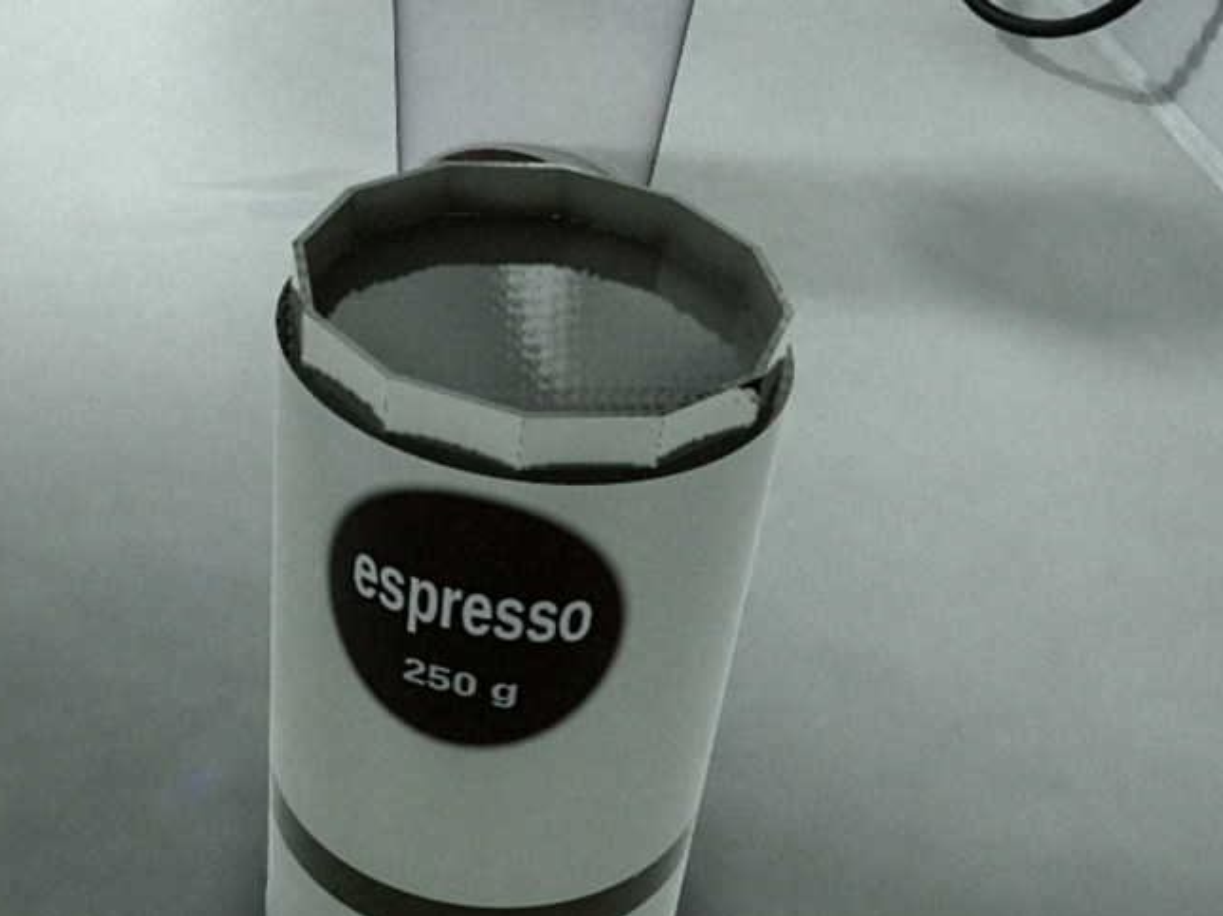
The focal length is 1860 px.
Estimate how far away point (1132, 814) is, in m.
0.38
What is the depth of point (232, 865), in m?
0.34
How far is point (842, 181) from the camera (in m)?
0.59
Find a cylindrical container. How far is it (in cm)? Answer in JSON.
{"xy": [584, 543], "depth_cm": 24.1}
